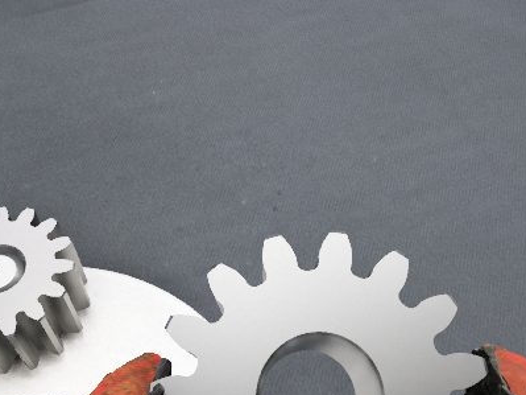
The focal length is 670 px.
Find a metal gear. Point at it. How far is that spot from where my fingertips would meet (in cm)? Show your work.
Where the fingertips would meet: pixel (312, 394), depth ≈ 9.4 cm
Metal gear: pixel (318, 317), depth ≈ 8.5 cm
Ahead = object depth − fingertip depth = 8.5 − 9.4 = -0.9 cm
Right of the fingertips ≈ 0.0 cm
Down from the fingertips ≈ -1.3 cm
Distance = √(ahead² + right² + down²) = √((-0.9)² + 0.0² + (-1.3)²) = 1.6 cm
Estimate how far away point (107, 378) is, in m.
0.085
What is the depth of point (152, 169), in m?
0.253
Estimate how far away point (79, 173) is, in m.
0.251
